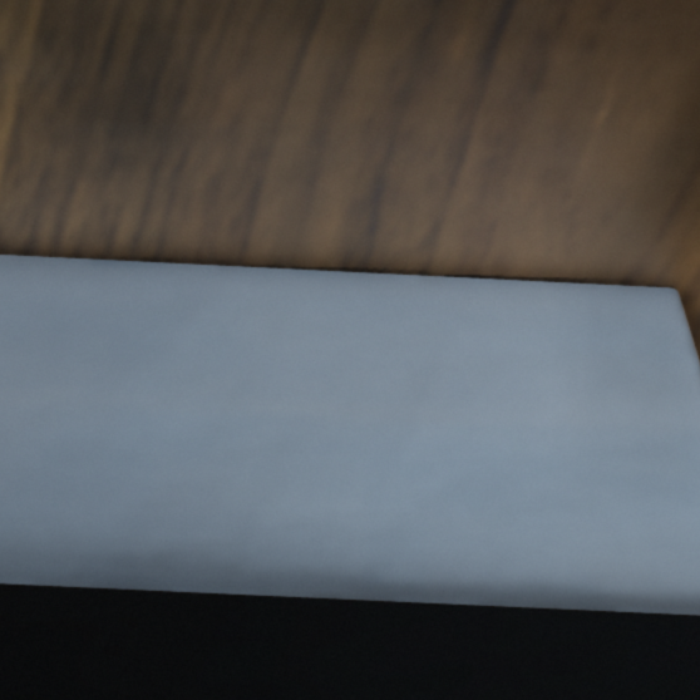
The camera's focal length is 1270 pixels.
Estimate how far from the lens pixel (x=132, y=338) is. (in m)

0.178

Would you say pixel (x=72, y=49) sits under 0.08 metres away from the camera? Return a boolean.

false

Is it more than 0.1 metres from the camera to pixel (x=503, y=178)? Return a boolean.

true

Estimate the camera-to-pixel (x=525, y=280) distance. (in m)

0.194

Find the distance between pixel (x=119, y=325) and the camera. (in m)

0.180

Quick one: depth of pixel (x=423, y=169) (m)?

0.180

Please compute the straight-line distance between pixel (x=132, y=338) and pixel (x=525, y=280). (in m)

0.060

